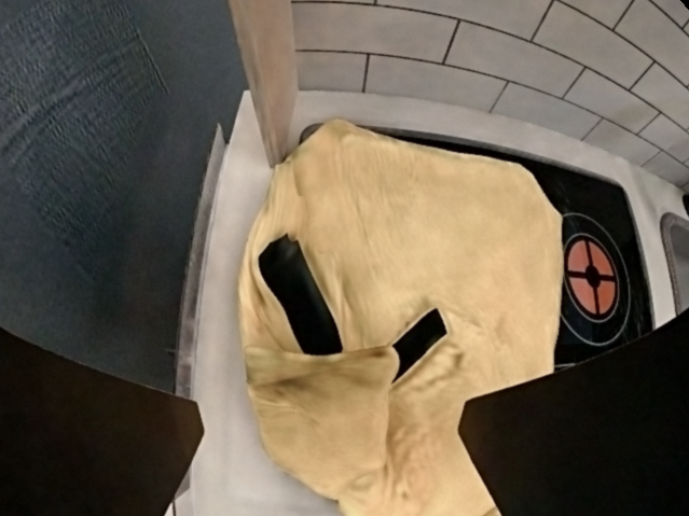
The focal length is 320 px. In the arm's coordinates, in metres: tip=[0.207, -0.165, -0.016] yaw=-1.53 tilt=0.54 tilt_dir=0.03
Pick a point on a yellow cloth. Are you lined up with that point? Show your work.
Yellow cloth: at (372, 335)
Going straight down, the gripper lands at: (329, 405)
Offset right in the picture ≈ 0.020 m
Offset up in the picture ≈ 0.029 m
Picture right, in the arm's axes = (cos(yaw), sin(yaw)) = (cos(-1.53), sin(-1.53)) = (0.041, -0.999)
Picture up, in the arm's axes = (-sin(yaw), cos(yaw)) = (0.999, 0.041)
Move = offset right · picture right + offset up · picture up = 0.020 · (0.041, -0.999) + 0.029 · (0.999, 0.041) = (0.030, -0.019) m
Target = tip + move = (0.207, -0.165) + (0.030, -0.019) = (0.237, -0.184) m
Distance to move = √(0.030² + (-0.019)²) = 0.036 m
Lined up (within 0.02 m)? 0.036 ≥ 0.02, so no
